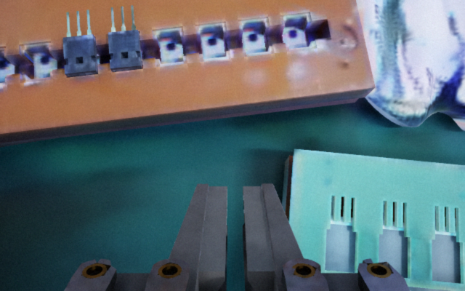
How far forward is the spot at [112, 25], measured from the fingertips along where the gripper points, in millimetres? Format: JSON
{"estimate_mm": 84}

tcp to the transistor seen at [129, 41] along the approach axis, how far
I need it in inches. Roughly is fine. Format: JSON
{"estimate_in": 3}

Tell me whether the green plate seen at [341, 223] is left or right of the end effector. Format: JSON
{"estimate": "right"}

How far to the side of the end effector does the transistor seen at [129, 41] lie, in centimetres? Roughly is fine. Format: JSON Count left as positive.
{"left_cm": 6}

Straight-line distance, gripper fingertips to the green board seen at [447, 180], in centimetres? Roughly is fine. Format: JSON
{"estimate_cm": 13}

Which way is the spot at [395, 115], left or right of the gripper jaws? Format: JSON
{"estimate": "right"}

